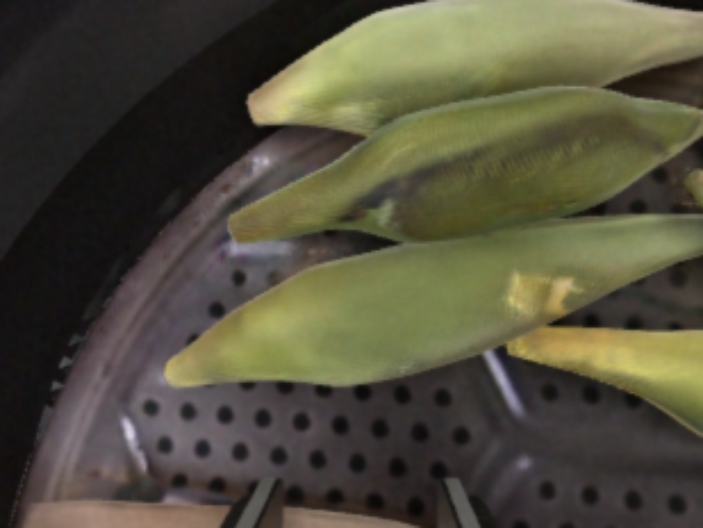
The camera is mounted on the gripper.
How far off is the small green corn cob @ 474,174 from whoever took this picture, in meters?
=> 0.103 meters
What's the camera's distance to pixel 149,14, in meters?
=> 0.117 meters
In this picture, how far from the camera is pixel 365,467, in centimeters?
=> 14.4 centimeters
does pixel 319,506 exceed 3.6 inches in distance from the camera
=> yep
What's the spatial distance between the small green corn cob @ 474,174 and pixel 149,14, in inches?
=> 4.6 inches
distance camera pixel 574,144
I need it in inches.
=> 4.0 inches
